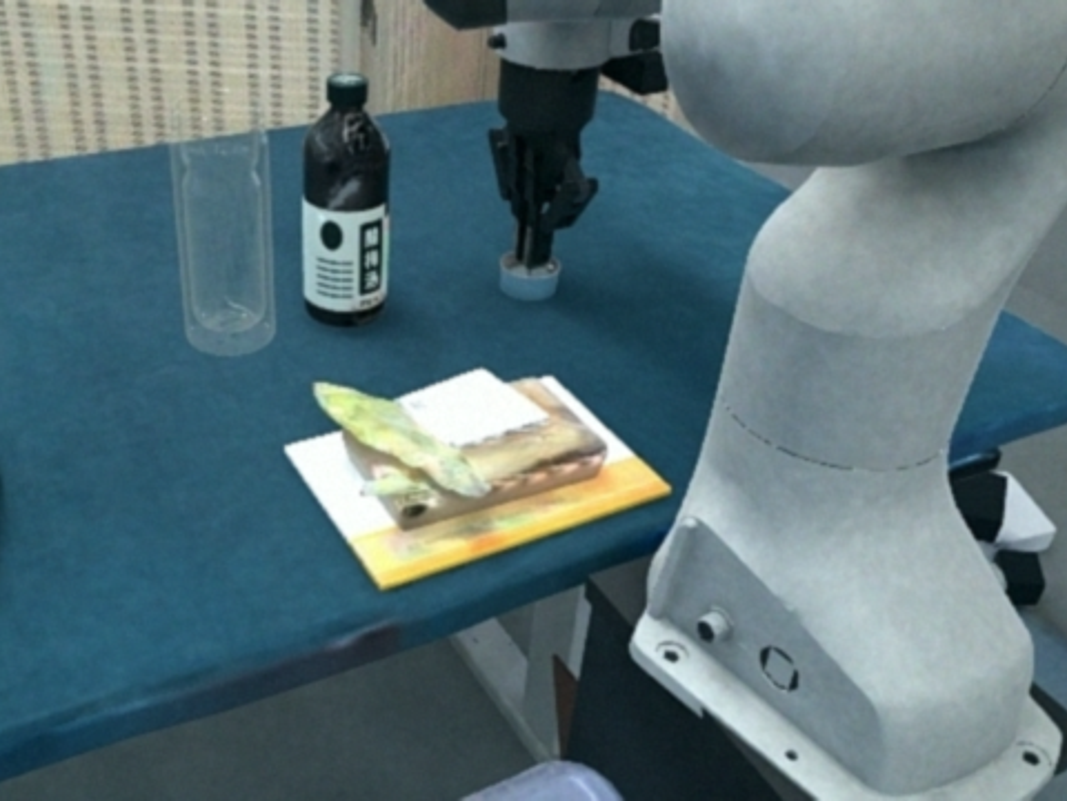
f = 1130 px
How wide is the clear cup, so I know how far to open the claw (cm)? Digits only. 6.6
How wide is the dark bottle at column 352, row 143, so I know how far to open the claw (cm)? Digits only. 6.5
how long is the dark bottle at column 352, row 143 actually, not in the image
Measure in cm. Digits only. 16.8
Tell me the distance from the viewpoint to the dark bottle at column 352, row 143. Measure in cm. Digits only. 80.3
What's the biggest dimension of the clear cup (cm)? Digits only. 19.0
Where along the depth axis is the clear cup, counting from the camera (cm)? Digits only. 74.5
